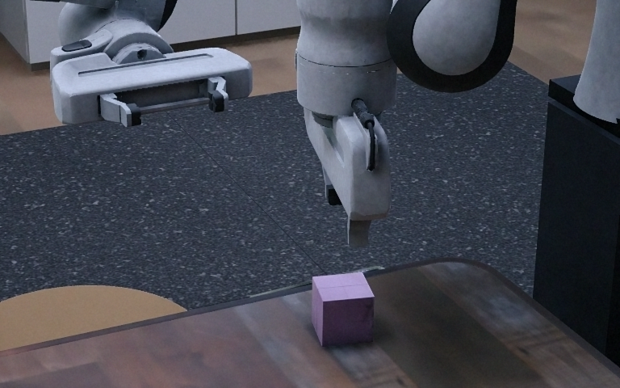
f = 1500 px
Going straight from the purple block at pixel (342,300) to point (467,71) covers 0.30 metres.
The distance from the camera to point (586,204) is 1.56 metres.
The camera sees the purple block at pixel (342,300) at a depth of 1.39 metres.
Point (467,71) sits 1.18 metres from the camera.
The distance between the camera and point (464,204) comes out to 3.31 metres.
The depth of point (140,227) is 3.19 metres.
The distance between the camera and point (580,166) comes out to 1.56 metres.
